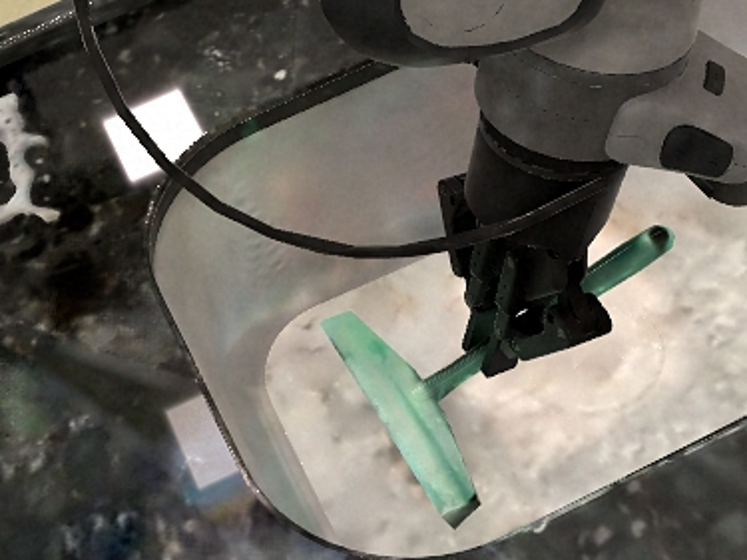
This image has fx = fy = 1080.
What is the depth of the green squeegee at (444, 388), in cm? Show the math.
Actual span ≈ 6.7 cm
Edge pixels: (384, 427), (479, 367)
Span in the image = sqrt((479 - 384)^2 + (427 - 367)^2) = 112 px
Depth = focal length * actual span / span in the image = 1080 * 6.7 / 112 = 64.6 cm
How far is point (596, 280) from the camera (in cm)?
63.7
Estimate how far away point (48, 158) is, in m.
0.62
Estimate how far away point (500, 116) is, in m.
0.48
